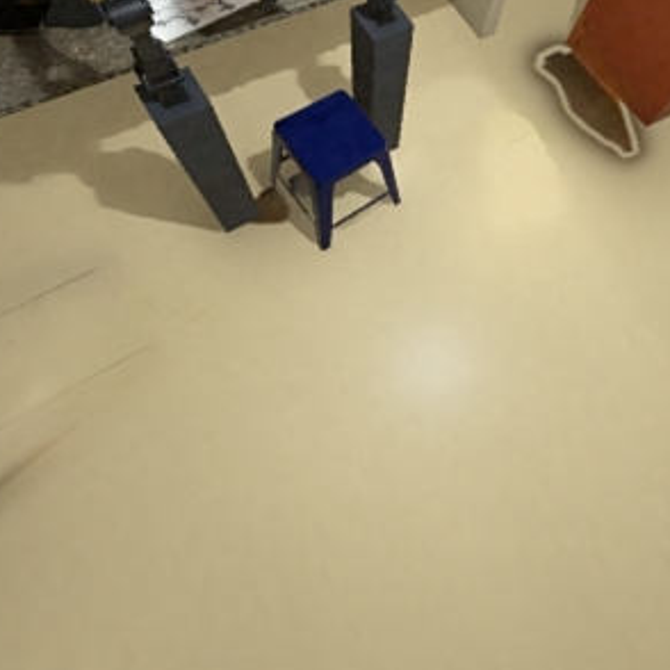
point (270, 17) depth value:
138 centimeters.
the blue stool at (347, 142) range from camera:
163 centimeters.
estimated depth of point (124, 60):
138 centimeters.
point (39, 96) distance to camera:
138 centimeters.
camera-to-point (210, 158) distance:
157 centimeters.
distance between the blue stool at (347, 142) and point (210, 158):
41 centimeters.
